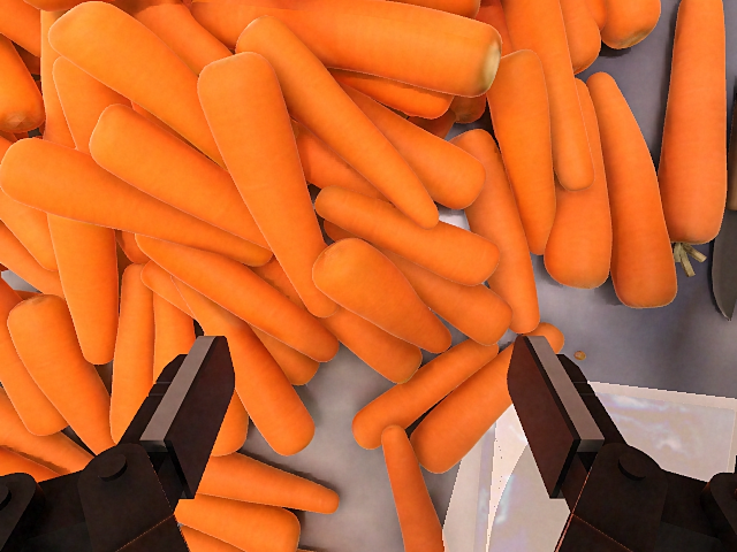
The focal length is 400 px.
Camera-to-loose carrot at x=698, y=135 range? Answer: Approximately 30.0 centimetres
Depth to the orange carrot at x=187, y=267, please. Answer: Approximately 30.4 centimetres
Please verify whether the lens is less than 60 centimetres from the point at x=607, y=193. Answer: Yep
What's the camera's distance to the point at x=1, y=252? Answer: Approximately 33.4 centimetres
